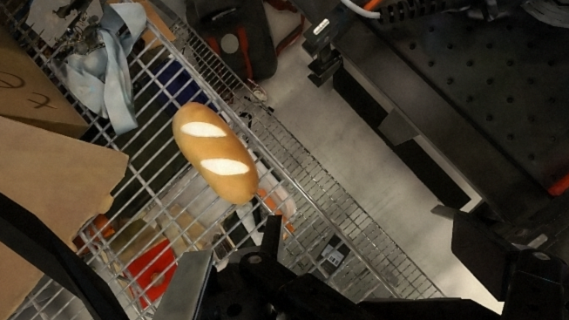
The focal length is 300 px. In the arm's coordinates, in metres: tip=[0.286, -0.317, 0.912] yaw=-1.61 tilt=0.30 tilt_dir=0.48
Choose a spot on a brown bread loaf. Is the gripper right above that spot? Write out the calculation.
Brown bread loaf: pixel (206, 155)
Spot straight below the gripper: (348, 172)
Error right in the image ≈ -0.157 m
Error up in the image ≈ 0.043 m
Image right, in the arm's axes = (cos(yaw), sin(yaw)) = (cos(-1.61), sin(-1.61)) = (-0.039, -0.999)
Image up, in the arm's axes = (-sin(yaw), cos(yaw)) = (0.999, -0.039)
Move = error right × image right + error up × image up = -0.157 × (-0.039, -0.999) + 0.043 × (0.999, -0.039) = (0.049, 0.155) m
New position = tip + move = (0.286, -0.317) + (0.049, 0.155) = (0.335, -0.162) m
Distance to move = √(0.049² + 0.155²) = 0.163 m
Lined up (within 0.02 m)? 0.163 ≥ 0.02, so no
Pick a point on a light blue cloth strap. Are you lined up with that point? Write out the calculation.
Light blue cloth strap: pixel (80, 74)
Spot straight below the gripper: (348, 172)
Error right in the image ≈ -0.362 m
Error up in the image ≈ 0.159 m
Image right, in the arm's axes = (cos(yaw), sin(yaw)) = (cos(-1.61), sin(-1.61)) = (-0.039, -0.999)
Image up, in the arm's axes = (-sin(yaw), cos(yaw)) = (0.999, -0.039)
Move = error right × image right + error up × image up = -0.362 × (-0.039, -0.999) + 0.159 × (0.999, -0.039) = (0.173, 0.355) m
New position = tip + move = (0.286, -0.317) + (0.173, 0.355) = (0.459, 0.038) m
Distance to move = √(0.173² + 0.355²) = 0.395 m
Lined up (within 0.02 m)? 0.395 ≥ 0.02, so no
